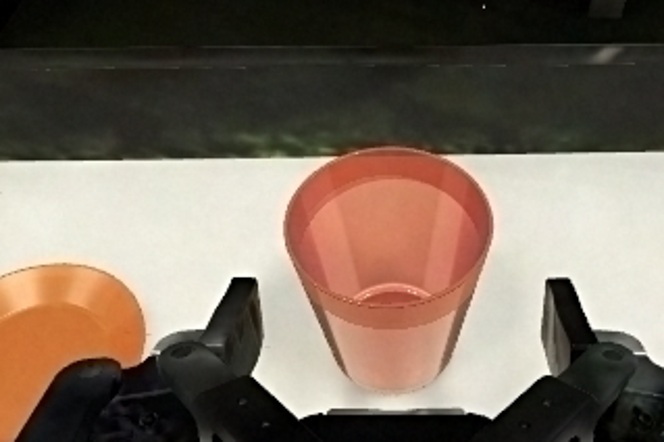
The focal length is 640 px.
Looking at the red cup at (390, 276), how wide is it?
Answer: roughly 0.071 metres
